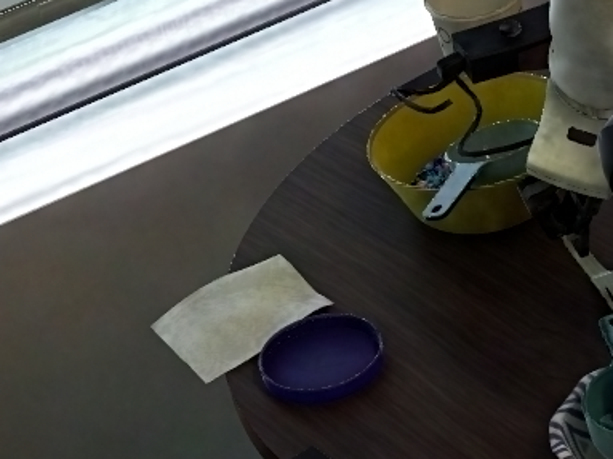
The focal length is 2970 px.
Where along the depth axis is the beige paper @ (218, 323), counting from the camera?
Depth: 2.36 m.
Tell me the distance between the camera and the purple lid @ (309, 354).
It's roughly 2.31 m from the lens.
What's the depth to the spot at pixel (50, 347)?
Its depth is about 3.02 m.
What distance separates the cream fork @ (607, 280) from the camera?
That's 2.29 m.
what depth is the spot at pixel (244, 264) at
I'd estimate 2.43 m.
